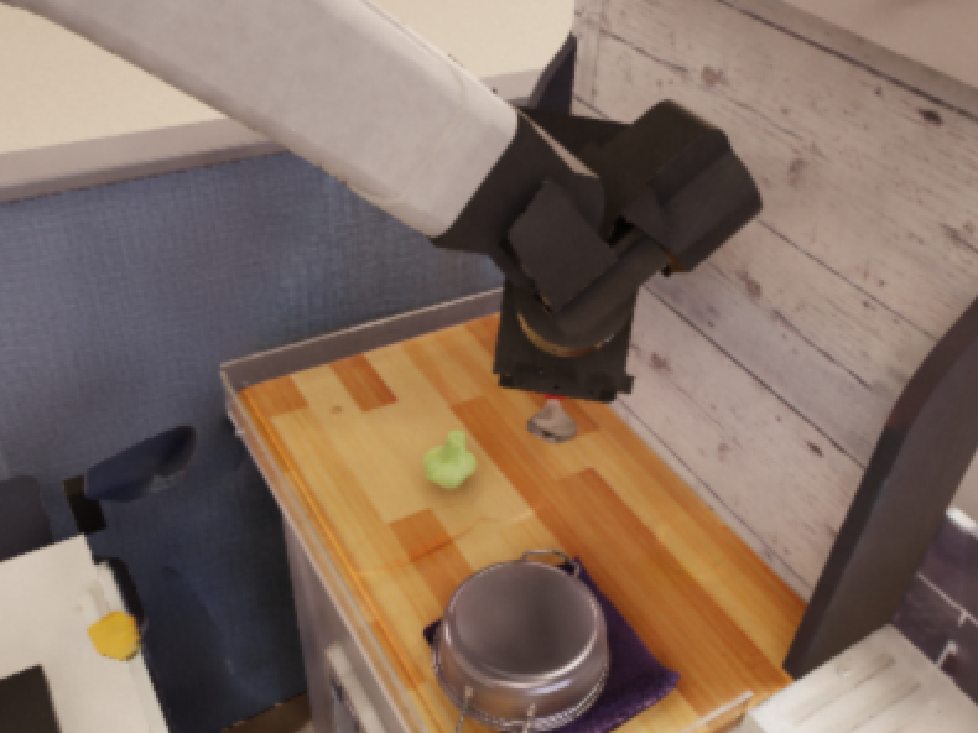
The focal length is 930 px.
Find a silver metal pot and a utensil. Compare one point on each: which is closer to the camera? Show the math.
Silver metal pot: pixel (518, 630), depth ≈ 48.8 cm
Utensil: pixel (553, 412), depth ≈ 60.0 cm
Comparison: 48.8 < 60.0
Answer: silver metal pot
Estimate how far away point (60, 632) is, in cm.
51.4
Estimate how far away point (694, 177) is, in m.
0.41
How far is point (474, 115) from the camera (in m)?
0.32
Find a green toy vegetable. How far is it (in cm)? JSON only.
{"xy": [441, 469], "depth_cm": 61.6}
